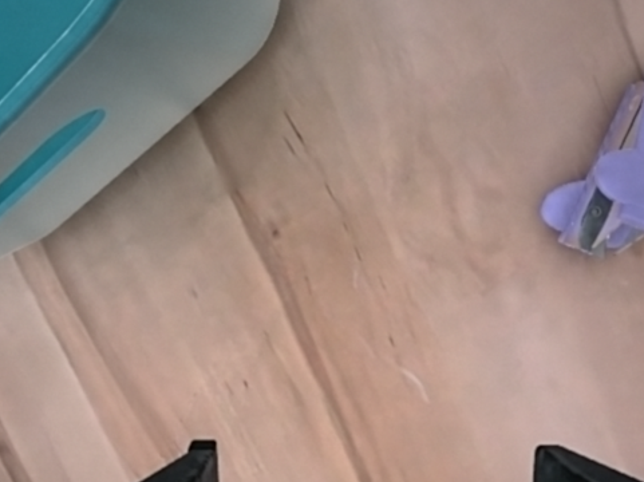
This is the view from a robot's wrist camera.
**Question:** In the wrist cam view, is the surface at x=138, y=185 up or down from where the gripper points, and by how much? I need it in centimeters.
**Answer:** 5.1 cm up

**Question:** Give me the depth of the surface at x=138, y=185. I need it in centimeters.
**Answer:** Roughly 20.8 cm

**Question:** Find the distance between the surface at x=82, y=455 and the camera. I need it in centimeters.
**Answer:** Roughly 23.8 cm

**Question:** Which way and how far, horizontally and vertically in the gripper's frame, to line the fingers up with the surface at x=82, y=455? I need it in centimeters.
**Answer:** 11.1 cm left and 6.2 cm down

